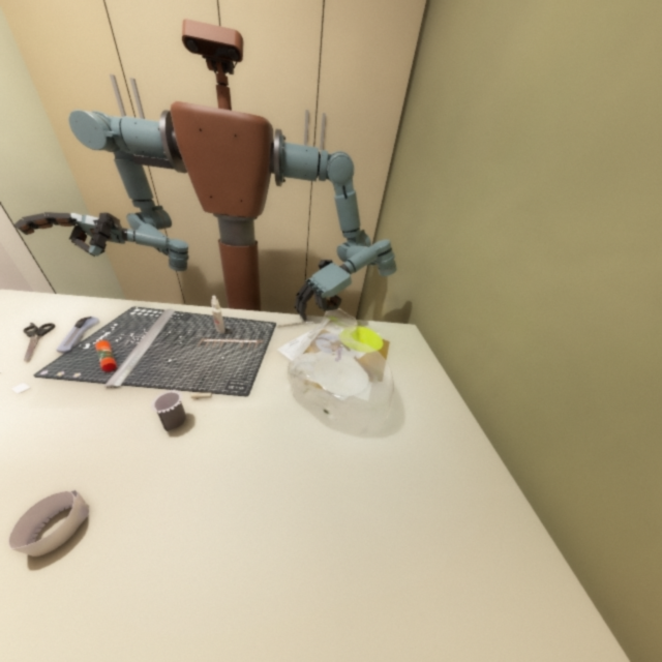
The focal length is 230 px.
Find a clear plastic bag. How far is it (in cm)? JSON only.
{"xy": [329, 382], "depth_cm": 47.9}
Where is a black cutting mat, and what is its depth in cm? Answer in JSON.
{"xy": [207, 362], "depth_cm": 58.3}
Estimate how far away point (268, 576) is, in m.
0.301
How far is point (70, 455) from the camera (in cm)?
38.4
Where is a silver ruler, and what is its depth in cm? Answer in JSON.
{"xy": [120, 372], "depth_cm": 51.7}
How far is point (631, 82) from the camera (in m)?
0.326
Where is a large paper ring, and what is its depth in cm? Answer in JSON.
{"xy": [54, 503], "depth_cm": 31.7}
